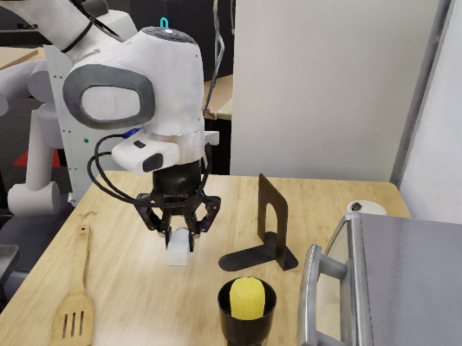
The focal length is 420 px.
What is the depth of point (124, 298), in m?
0.703
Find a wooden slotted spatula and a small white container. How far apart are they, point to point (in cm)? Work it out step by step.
Wooden slotted spatula: pixel (73, 303), depth ≈ 67.9 cm
Small white container: pixel (179, 238), depth ≈ 70.4 cm
Offset across the image ≈ 19.6 cm
Depth offset = 70.4 − 67.9 = 2.5 cm
Distance = √(offset across the image² + depth offset²) = √(19.6² + 2.5²) = 19.8 cm
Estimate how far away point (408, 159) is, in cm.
105.6
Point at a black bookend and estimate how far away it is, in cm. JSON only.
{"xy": [241, 262], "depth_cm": 79.3}
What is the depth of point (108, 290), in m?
0.717
